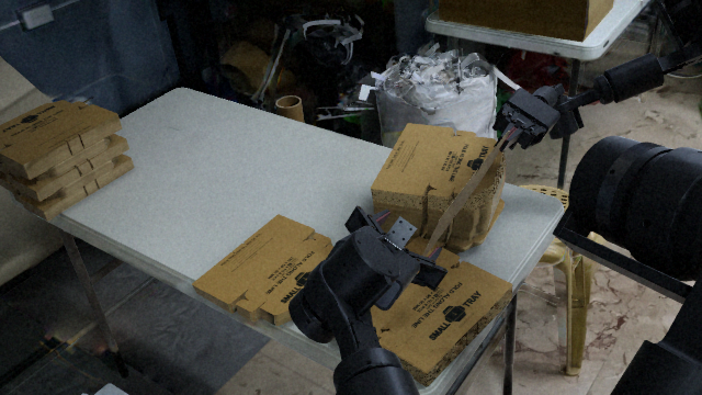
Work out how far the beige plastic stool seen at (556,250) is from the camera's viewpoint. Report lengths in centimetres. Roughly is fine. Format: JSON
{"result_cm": 180}
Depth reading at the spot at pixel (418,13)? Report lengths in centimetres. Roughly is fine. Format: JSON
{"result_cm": 251}
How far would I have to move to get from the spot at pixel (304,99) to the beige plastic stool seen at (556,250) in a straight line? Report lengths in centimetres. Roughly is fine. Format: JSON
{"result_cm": 131}
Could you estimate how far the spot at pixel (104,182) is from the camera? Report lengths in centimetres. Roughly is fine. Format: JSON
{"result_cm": 166}
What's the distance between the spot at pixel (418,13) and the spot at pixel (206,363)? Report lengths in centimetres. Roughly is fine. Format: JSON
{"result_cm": 144}
